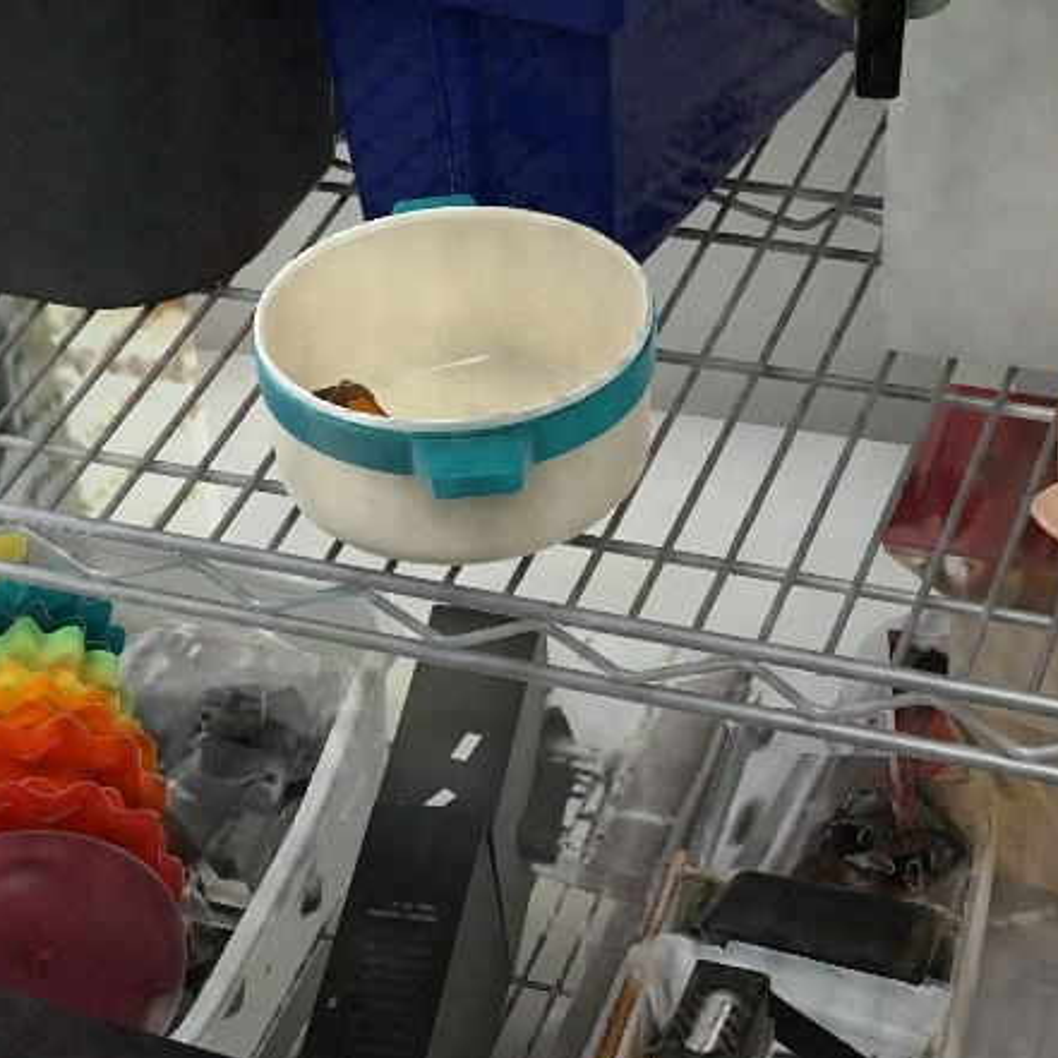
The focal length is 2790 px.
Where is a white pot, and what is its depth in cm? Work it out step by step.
Location: (502, 351)
Endpoints: (259, 380), (650, 380)
Apparent size = 650 − 259 = 391 px
True size ≈ 11.9 cm
Distance from the camera = focal length × true size / apparent size = 2790 × 11.9 / 391 = 84.9 cm
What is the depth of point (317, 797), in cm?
146.0
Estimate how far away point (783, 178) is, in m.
2.018
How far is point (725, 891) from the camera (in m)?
1.217
